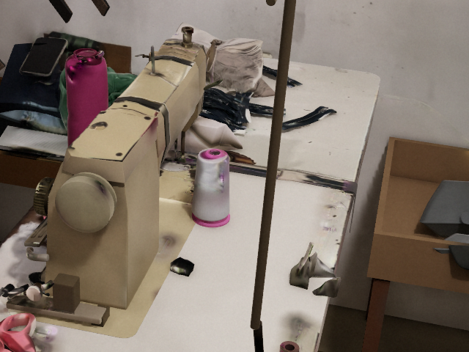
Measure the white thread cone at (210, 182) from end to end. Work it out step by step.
Actual size ~ 12.6 cm
Edge pixels: (210, 148), (210, 227)
Apparent size = 227 - 148 = 79 px
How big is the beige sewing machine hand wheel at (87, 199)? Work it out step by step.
Actual size ~ 7.7 cm
Edge pixels: (69, 226), (103, 177)
Apparent size = sqrt((103 - 69)**2 + (226 - 177)**2) = 60 px
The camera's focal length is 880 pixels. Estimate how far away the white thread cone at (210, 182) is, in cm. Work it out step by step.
Distance = focal length * actual size / apparent size = 880 * 12.6 / 79 = 140.4 cm
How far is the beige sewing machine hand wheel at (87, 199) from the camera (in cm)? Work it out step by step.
Distance = focal length * actual size / apparent size = 880 * 7.7 / 60 = 112.9 cm
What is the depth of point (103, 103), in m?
1.398
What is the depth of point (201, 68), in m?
1.453
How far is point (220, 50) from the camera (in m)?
1.844
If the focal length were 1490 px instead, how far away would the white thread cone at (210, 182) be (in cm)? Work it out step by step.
Distance = focal length * actual size / apparent size = 1490 * 12.6 / 79 = 237.6 cm
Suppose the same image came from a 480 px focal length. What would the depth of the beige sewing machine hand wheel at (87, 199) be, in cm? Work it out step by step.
Distance = focal length * actual size / apparent size = 480 * 7.7 / 60 = 61.6 cm
